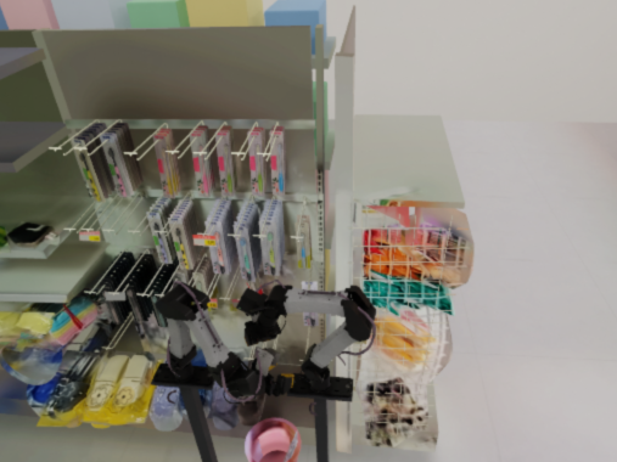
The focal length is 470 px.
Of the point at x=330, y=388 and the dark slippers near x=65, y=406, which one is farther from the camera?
The dark slippers near x=65, y=406.
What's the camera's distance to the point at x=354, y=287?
128 centimetres.
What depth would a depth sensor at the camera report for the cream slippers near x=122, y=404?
193 centimetres.
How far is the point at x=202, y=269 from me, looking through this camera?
179 centimetres.
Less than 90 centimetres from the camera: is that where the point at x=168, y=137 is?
No.
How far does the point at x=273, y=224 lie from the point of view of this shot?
152 centimetres.
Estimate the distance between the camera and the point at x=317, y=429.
162 centimetres.
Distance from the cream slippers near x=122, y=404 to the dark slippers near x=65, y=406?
23 centimetres.
